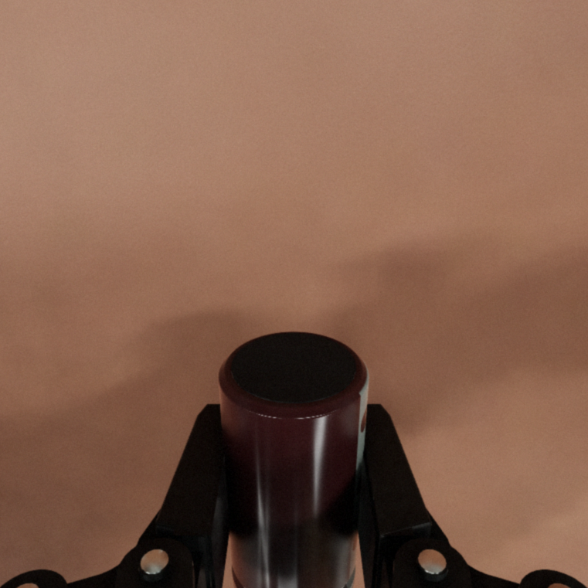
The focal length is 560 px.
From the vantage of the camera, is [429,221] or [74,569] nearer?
[429,221]

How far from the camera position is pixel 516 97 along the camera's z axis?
138 millimetres

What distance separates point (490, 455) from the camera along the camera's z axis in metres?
0.185

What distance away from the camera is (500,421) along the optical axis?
0.588 ft

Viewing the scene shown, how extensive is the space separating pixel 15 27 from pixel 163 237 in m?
0.060

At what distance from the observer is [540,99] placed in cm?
13.8

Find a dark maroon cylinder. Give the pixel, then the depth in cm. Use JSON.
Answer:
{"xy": [286, 541], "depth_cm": 11.3}

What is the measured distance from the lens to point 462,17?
0.430ft

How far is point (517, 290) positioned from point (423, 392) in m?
0.042

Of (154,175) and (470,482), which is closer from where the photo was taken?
(154,175)

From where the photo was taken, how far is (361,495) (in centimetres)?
11.9

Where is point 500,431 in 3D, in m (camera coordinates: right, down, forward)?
(0.066, 0.044, 0.181)

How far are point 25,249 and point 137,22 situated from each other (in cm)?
6.8

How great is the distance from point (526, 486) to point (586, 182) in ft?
0.340

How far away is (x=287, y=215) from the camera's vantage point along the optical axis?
0.498 feet

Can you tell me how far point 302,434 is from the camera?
10.1cm

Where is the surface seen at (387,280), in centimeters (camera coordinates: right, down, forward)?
(2.6, -0.4, 15.9)

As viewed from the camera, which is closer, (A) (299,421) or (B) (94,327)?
(A) (299,421)
